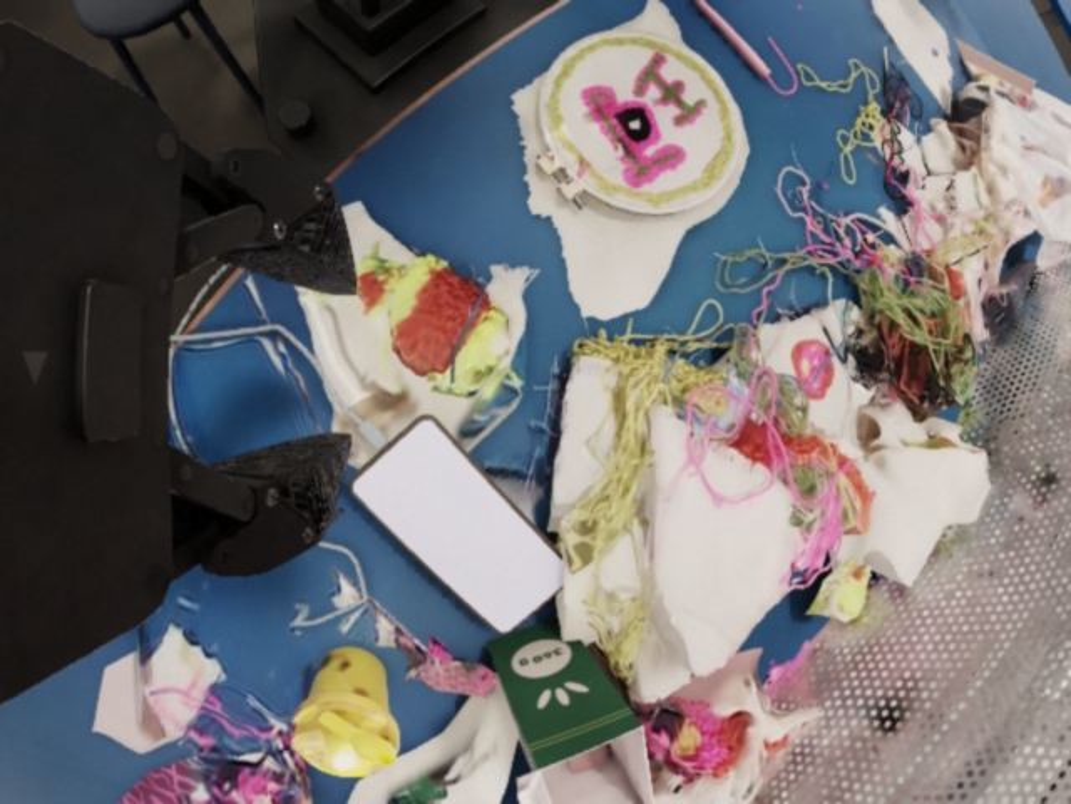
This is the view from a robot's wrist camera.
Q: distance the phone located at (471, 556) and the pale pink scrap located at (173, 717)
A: 32.6 centimetres.
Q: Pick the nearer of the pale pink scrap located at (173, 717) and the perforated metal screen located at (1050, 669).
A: The perforated metal screen.
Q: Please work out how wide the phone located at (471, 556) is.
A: 7.3 centimetres.
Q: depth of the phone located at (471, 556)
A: 34.0 centimetres.
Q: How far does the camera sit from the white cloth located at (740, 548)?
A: 32.5 centimetres.
